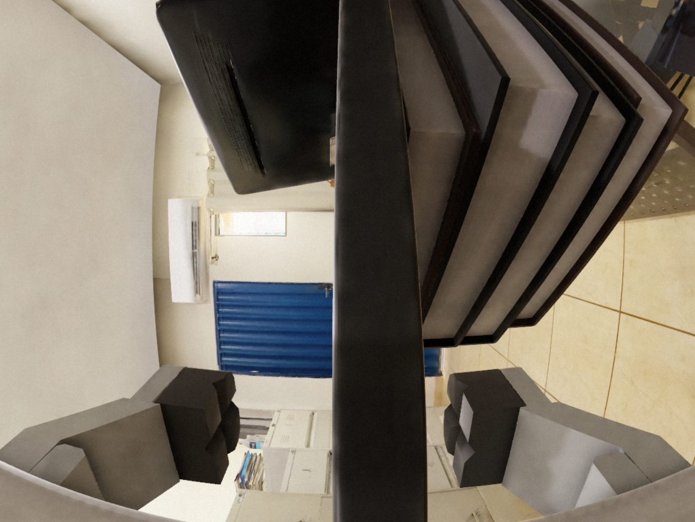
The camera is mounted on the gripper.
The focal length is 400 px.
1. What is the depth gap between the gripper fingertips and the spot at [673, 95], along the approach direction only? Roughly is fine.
7 centimetres.
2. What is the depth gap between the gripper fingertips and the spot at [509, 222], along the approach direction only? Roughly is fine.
10 centimetres.
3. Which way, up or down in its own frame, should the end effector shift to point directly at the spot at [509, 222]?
Up.
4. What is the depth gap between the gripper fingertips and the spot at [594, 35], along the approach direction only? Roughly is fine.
13 centimetres.
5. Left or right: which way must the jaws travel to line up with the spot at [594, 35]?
Right.
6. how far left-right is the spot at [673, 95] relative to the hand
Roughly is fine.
Right: 15 centimetres.
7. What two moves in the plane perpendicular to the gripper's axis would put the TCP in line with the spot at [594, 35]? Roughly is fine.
Right: 15 centimetres, up: 14 centimetres.
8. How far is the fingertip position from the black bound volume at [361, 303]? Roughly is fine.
2 centimetres.
